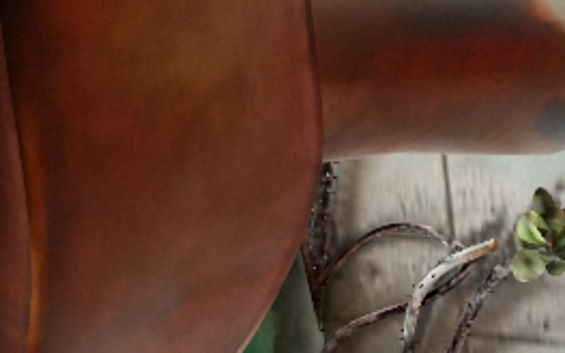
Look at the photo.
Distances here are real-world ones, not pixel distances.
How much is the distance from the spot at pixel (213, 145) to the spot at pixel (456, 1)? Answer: 47.4 centimeters.
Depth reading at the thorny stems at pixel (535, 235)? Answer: 94.4 centimeters.
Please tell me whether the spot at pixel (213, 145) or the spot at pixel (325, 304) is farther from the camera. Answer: The spot at pixel (325, 304).
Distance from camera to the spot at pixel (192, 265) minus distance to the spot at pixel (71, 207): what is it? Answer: 6.7 centimeters.
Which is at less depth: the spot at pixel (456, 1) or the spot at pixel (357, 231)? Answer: The spot at pixel (456, 1).
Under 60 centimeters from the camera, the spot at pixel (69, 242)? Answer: Yep.
